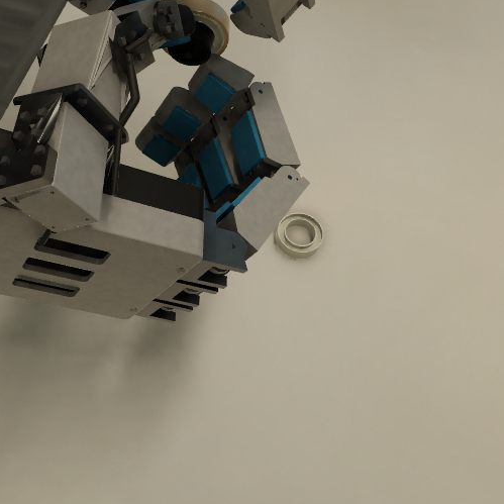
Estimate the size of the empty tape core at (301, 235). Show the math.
Physical size ~ 3.8 cm
Endpoints: (277, 228), (321, 242)
Size in the image = sqrt((321 - 277)**2 + (242 - 228)**2) = 46 px
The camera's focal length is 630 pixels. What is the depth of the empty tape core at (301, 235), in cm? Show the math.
Depth = focal length * physical size / size in the image = 630 * 3.8 / 46 = 52.0 cm
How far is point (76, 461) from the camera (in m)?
0.446
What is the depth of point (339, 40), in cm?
66.4
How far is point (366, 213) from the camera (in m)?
0.555
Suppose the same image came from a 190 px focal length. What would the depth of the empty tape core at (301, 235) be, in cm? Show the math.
Depth = focal length * physical size / size in the image = 190 * 3.8 / 46 = 15.7 cm
